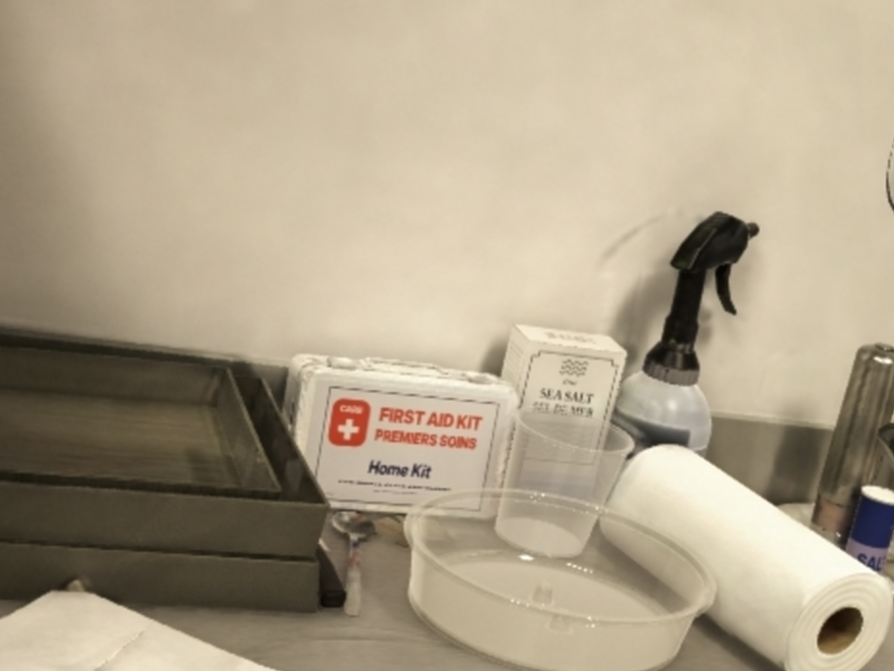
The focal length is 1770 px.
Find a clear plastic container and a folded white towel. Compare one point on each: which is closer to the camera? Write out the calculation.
Clear plastic container: pixel (558, 581), depth ≈ 152.1 cm
Folded white towel: pixel (27, 648), depth ≈ 117.6 cm
Comparison: 117.6 < 152.1
Closer: folded white towel
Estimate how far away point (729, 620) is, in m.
1.47
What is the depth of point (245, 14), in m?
1.48
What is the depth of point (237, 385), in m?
1.57
